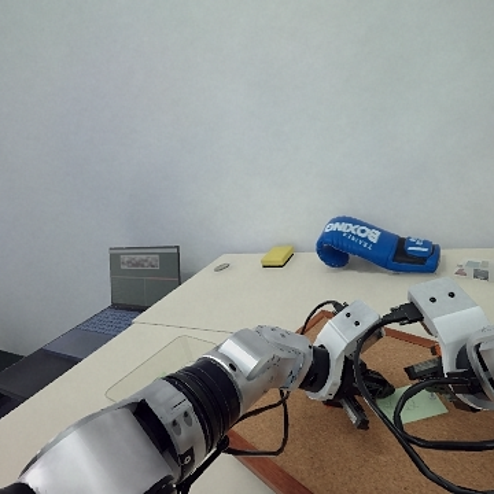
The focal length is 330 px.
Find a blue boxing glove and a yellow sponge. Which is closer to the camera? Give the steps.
Blue boxing glove: at (378, 243), depth ≈ 75.4 cm
Yellow sponge: at (269, 260), depth ≈ 92.6 cm
Depths: 75.4 < 92.6
Closer: blue boxing glove
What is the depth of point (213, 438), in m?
0.232
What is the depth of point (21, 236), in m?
1.655
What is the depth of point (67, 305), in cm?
172.8
